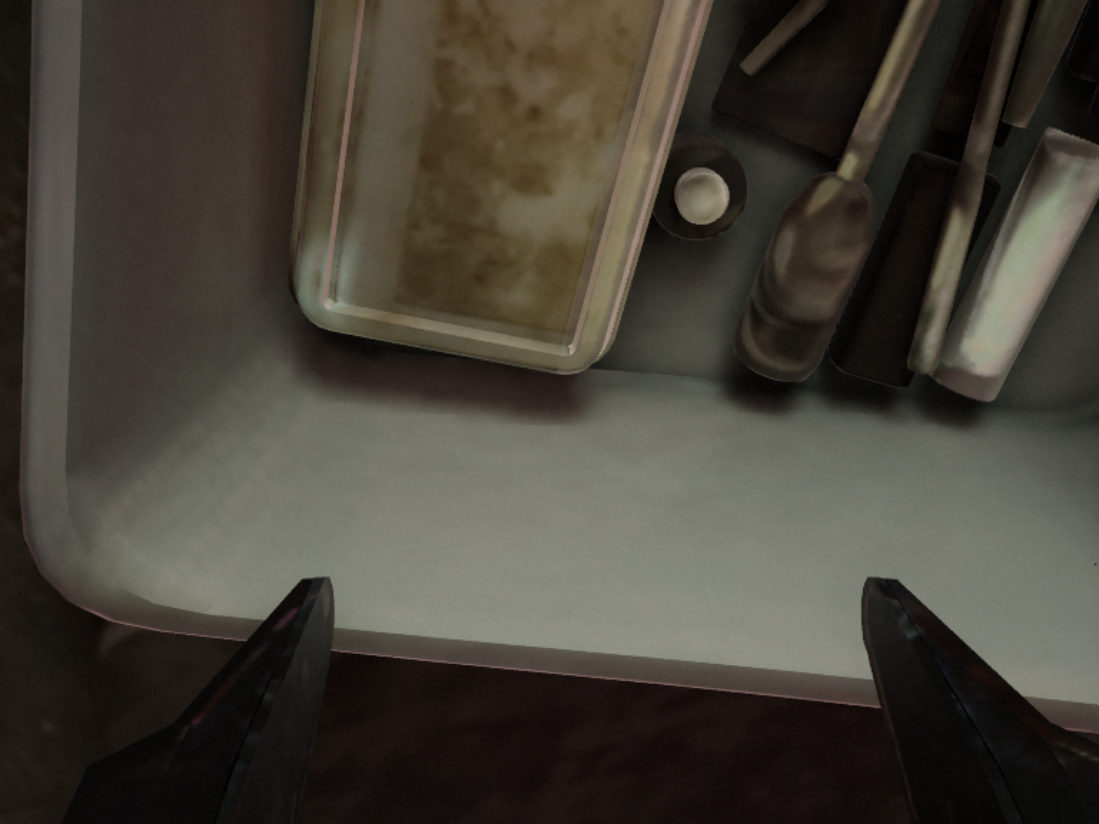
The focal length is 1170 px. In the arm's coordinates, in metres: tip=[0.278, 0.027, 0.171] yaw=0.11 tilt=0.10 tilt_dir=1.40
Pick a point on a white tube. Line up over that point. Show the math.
White tube: pixel (1033, 233)
Where the gripper would land: (563, 308)
Error right in the image ≈ 0.092 m
Error up in the image ≈ 0.008 m
Image right, in the arm's axes = (cos(yaw), sin(yaw)) = (cos(0.11), sin(0.11)) = (0.994, 0.110)
Image up, in the arm's axes = (-sin(yaw), cos(yaw)) = (-0.110, 0.994)
Move = error right · image right + error up · image up = 0.092 · (0.994, 0.110) + 0.008 · (-0.110, 0.994) = (0.091, 0.018) m
Target = tip + move = (0.278, 0.027) + (0.091, 0.018) = (0.369, 0.045) m
Length of the move = √(0.091² + 0.018²) = 0.093 m
Lined up before the move (within 0.02 m)? 0.093 ≥ 0.02, so no
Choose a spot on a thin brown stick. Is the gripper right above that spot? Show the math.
Thin brown stick: pixel (759, 56)
Where the gripper would land: (563, 308)
Error right in the image ≈ 0.038 m
Error up in the image ≈ 0.041 m
Image right, in the arm's axes = (cos(yaw), sin(yaw)) = (cos(0.11), sin(0.11)) = (0.994, 0.110)
Image up, in the arm's axes = (-sin(yaw), cos(yaw)) = (-0.110, 0.994)
Move = error right · image right + error up · image up = 0.038 · (0.994, 0.110) + 0.041 · (-0.110, 0.994) = (0.033, 0.045) m
Target = tip + move = (0.278, 0.027) + (0.033, 0.045) = (0.311, 0.072) m
Length of the move = √(0.033² + 0.045²) = 0.056 m
Lined up (within 0.02 m)? 0.056 ≥ 0.02, so no
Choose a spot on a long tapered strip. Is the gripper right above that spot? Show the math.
Long tapered strip: pixel (1049, 19)
Where the gripper would land: (563, 308)
Error right in the image ≈ 0.087 m
Error up in the image ≈ 0.049 m
Image right, in the arm's axes = (cos(yaw), sin(yaw)) = (cos(0.11), sin(0.11)) = (0.994, 0.110)
Image up, in the arm's axes = (-sin(yaw), cos(yaw)) = (-0.110, 0.994)
Move = error right · image right + error up · image up = 0.087 · (0.994, 0.110) + 0.049 · (-0.110, 0.994) = (0.081, 0.058) m
Target = tip + move = (0.278, 0.027) + (0.081, 0.058) = (0.359, 0.085) m
Length of the move = √(0.081² + 0.058²) = 0.100 m
Lined up (within 0.02 m)? 0.100 ≥ 0.02, so no
